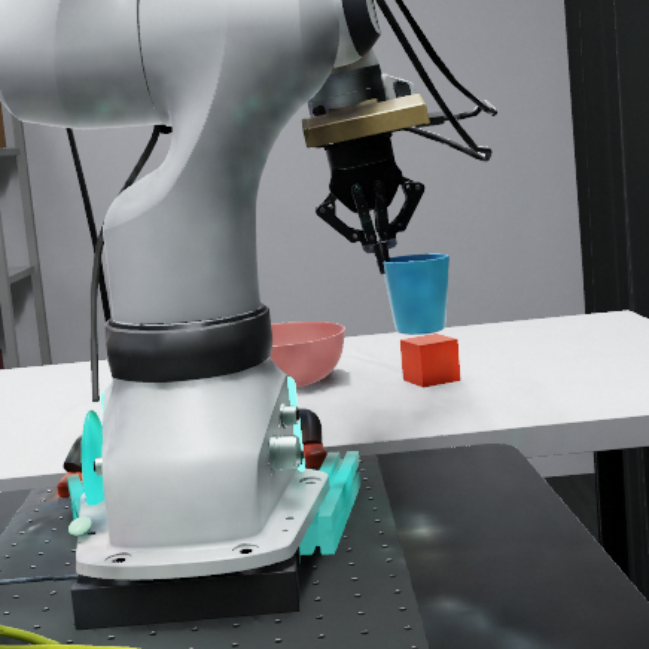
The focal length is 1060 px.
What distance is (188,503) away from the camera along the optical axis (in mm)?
663

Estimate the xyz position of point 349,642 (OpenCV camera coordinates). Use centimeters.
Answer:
(1.4, 18.2, 61.8)

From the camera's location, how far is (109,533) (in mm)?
677

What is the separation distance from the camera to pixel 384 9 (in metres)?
0.938

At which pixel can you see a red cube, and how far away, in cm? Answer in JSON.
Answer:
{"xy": [416, 352], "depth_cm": 131.4}

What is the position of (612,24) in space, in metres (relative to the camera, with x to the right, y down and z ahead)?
(0.645, -0.675, 2.357)

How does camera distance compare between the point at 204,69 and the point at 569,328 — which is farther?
the point at 569,328

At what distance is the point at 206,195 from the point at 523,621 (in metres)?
0.339

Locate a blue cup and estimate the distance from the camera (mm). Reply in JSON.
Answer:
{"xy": [416, 273], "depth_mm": 1172}

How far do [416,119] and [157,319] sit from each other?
0.463 metres

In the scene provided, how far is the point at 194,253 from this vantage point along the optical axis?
28.20 inches

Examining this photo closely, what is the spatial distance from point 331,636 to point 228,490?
0.356ft

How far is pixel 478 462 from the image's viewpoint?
0.966 m

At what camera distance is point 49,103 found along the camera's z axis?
2.366 feet

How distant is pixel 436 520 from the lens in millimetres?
833

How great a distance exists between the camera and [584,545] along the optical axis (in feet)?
2.496

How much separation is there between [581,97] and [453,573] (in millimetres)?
2142
